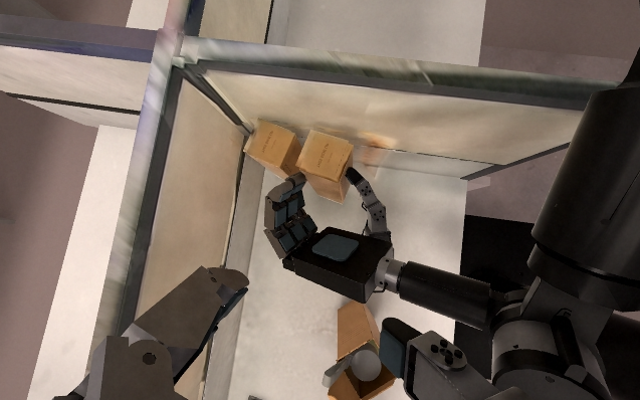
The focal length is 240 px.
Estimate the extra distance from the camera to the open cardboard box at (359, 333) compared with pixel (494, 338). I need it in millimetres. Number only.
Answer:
174
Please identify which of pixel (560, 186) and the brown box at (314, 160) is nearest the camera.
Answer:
pixel (560, 186)
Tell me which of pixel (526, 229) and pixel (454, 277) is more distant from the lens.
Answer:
pixel (526, 229)
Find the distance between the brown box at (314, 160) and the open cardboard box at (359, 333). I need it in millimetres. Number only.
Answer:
289
